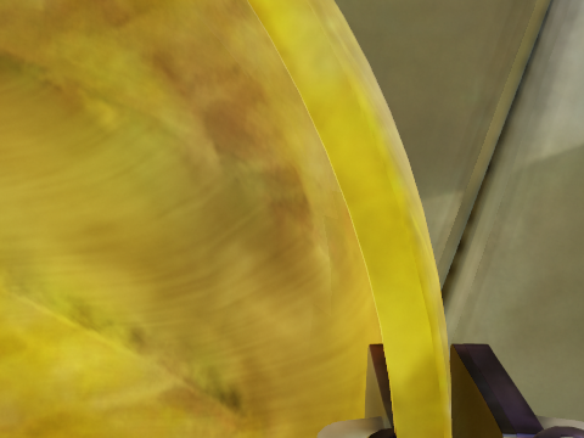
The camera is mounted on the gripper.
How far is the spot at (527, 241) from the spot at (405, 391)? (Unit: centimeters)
31 cm
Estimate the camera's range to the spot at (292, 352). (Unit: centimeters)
24 cm
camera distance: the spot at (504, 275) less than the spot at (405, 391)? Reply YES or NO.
NO
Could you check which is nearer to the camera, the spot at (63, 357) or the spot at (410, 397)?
the spot at (410, 397)
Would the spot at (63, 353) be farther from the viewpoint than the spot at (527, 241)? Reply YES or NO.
NO
